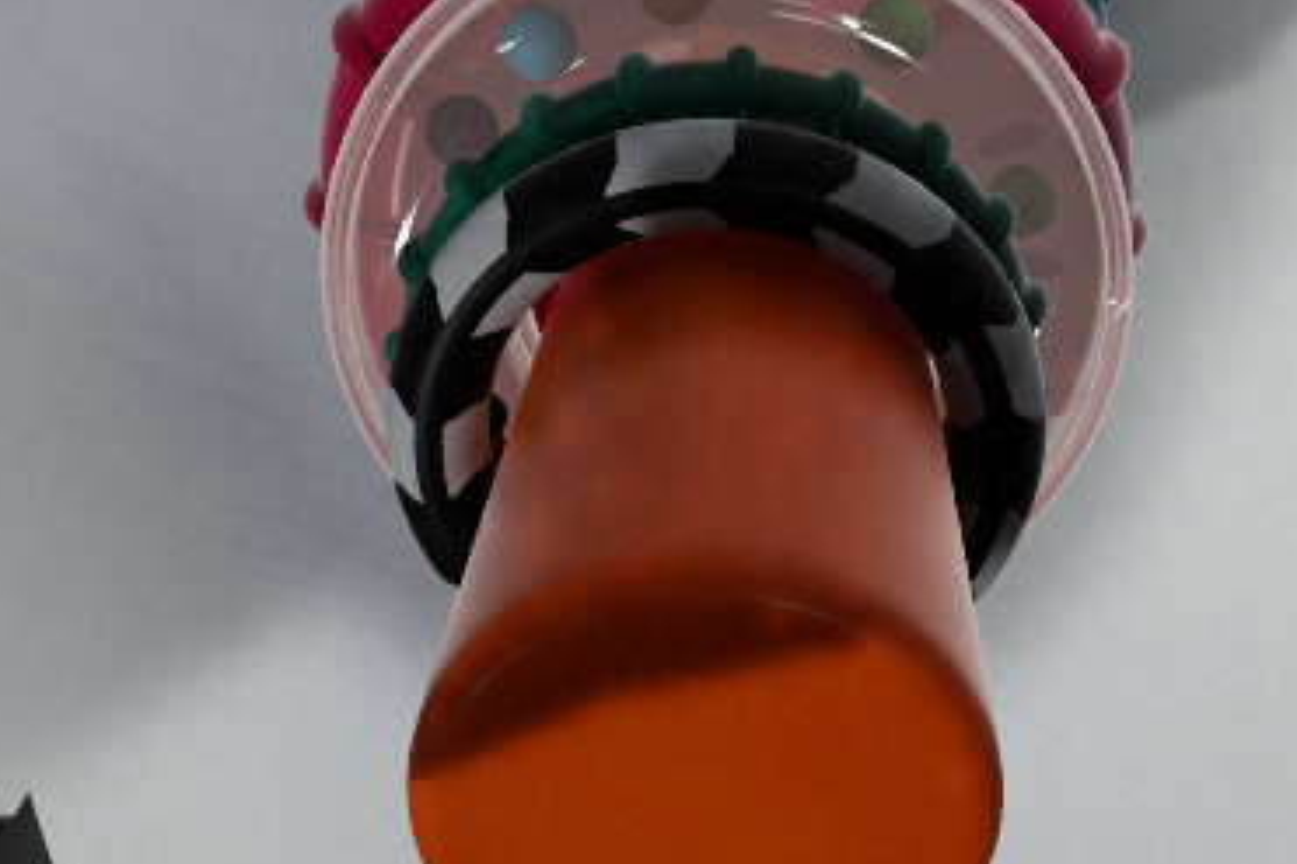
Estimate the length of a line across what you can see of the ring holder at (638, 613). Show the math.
Real span ≈ 3.8 cm
Edge pixels: (472, 554), (996, 724)
Span in pixels = √((996 − 472)² + (724 − 554)²) = 551 px
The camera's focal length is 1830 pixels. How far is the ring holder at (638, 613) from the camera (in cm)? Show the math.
Depth = focal length × real span / span in pixels = 1830 × 3.8 / 551 = 12.6 cm
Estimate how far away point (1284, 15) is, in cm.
29.5
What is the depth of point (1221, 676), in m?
0.35
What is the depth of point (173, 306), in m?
0.32
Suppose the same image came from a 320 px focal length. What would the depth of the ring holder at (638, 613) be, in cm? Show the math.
Depth = focal length × real span / span in pixels = 320 × 3.8 / 551 = 2.2 cm
